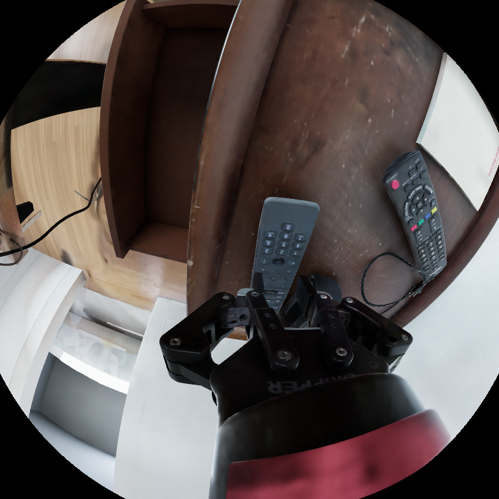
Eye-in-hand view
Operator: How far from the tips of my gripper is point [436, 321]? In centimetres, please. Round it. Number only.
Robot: 38
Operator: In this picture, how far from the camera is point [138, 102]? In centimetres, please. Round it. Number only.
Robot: 17
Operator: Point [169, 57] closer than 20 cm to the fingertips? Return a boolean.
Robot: False
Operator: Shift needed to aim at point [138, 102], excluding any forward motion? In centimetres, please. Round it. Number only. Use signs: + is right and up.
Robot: (-17, +21)
